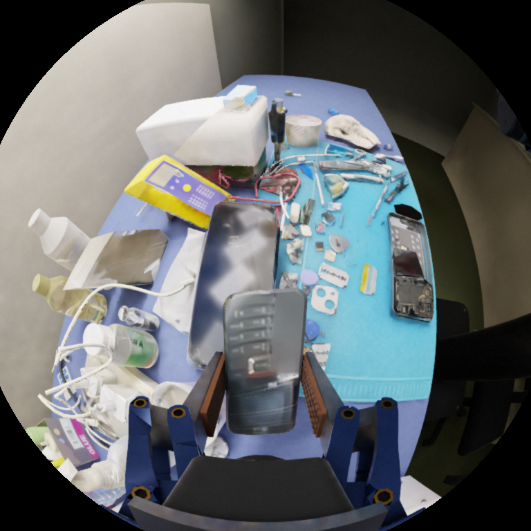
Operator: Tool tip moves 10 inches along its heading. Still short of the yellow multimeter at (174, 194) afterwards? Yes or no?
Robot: No.
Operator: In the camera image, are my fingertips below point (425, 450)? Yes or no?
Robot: No.
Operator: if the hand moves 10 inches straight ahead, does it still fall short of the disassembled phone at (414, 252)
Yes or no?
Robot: No.
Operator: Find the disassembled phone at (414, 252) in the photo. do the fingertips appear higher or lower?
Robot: Lower.
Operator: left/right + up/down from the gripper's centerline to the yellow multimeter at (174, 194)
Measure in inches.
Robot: left by 4.7; up by 5.8
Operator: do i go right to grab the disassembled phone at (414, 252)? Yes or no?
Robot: Yes.
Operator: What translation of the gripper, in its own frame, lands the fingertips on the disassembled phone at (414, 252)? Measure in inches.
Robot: right by 9.1; up by 2.9; forward by 5.3
